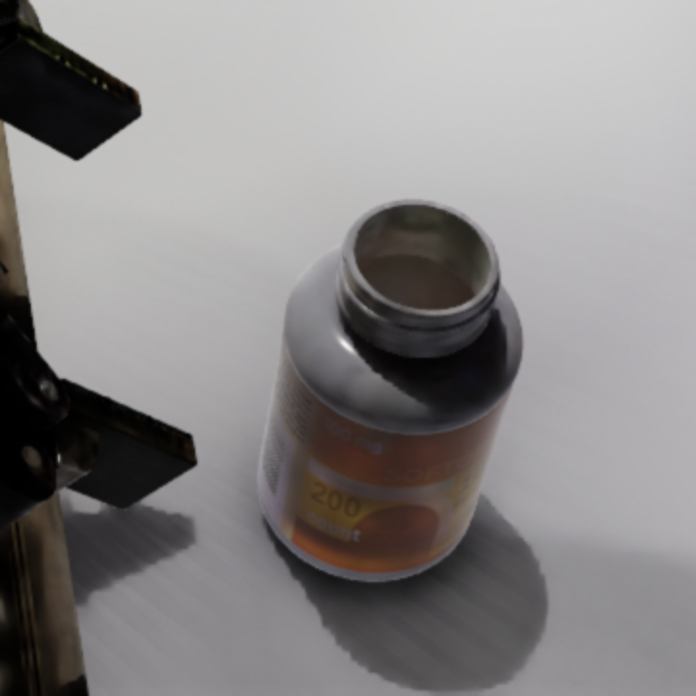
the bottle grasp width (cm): 5
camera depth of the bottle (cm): 53
